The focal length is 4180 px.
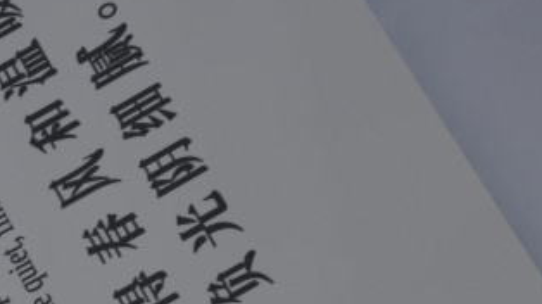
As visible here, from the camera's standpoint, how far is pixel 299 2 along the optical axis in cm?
57.6

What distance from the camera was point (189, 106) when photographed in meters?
0.57

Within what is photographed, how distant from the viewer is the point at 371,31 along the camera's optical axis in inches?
22.38

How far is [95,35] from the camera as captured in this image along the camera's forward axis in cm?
58.4

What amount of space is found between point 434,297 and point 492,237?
0.037 ft

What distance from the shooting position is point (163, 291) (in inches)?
21.83

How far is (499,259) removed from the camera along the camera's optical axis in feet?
1.77

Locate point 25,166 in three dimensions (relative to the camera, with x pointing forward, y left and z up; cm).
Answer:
(57.4, 3.4, -0.2)

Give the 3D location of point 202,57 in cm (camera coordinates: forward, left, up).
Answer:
(57.6, 0.9, 1.3)

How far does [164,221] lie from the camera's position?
0.56 metres

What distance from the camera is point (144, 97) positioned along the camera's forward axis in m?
0.57

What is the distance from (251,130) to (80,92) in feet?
0.09

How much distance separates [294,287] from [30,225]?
0.04m

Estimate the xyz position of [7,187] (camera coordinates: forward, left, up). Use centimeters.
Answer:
(57.3, 3.6, -0.5)

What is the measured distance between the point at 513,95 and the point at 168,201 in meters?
0.05

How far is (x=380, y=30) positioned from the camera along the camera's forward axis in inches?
22.37
